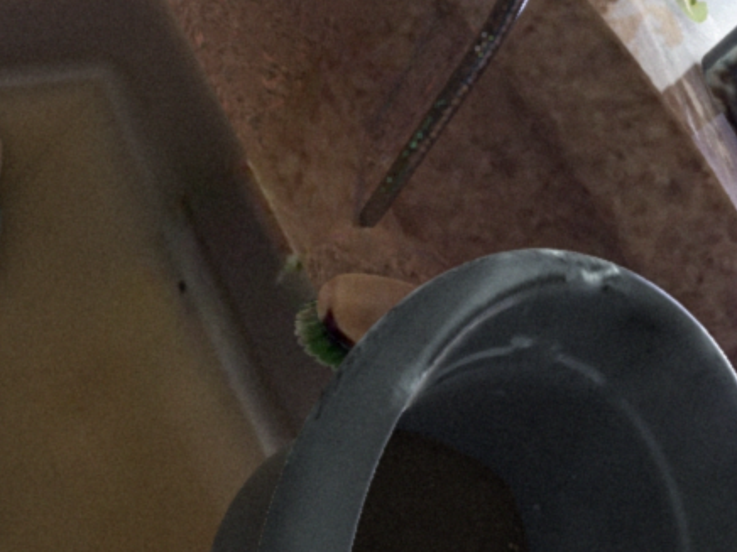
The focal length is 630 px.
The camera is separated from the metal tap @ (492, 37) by thirty-two centimetres.
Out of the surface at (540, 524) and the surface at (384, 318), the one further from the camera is the surface at (540, 524).
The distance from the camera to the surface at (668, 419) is twenty-one centimetres.
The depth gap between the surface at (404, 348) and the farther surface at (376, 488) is ten centimetres.
